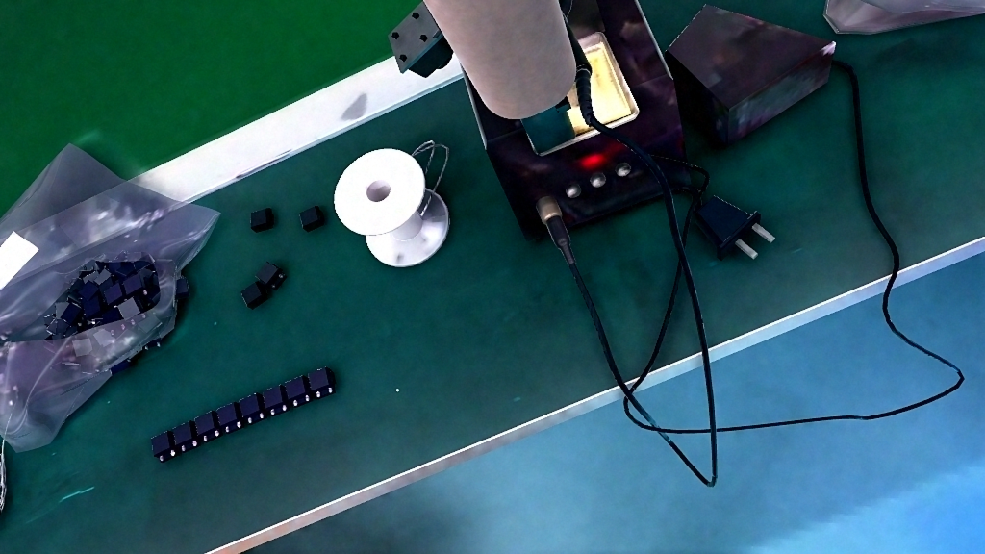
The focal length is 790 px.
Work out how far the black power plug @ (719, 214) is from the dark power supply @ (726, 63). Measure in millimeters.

The distance is about 107 mm.

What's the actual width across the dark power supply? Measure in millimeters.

95 mm, roughly.

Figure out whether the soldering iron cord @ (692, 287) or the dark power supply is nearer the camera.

It looks like the soldering iron cord is nearer.

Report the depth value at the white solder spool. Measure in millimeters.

About 568 mm.

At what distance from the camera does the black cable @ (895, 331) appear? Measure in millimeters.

It's 537 mm away.

